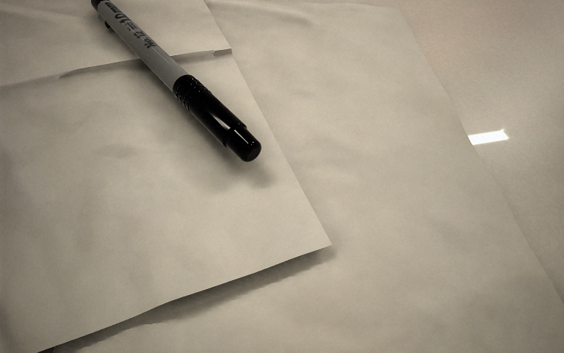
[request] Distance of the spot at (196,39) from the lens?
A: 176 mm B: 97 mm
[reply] A: 176 mm
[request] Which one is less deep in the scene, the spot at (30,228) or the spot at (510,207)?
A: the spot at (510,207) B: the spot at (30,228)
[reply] B: the spot at (30,228)
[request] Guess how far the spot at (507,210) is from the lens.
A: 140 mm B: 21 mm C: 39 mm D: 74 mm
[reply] A: 140 mm
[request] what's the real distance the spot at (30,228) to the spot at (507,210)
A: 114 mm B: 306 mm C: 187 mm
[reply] C: 187 mm
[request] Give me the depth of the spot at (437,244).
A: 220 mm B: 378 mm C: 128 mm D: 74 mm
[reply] C: 128 mm
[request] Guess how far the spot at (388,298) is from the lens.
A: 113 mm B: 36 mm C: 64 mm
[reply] A: 113 mm
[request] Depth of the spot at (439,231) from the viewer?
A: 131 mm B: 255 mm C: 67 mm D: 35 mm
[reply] A: 131 mm
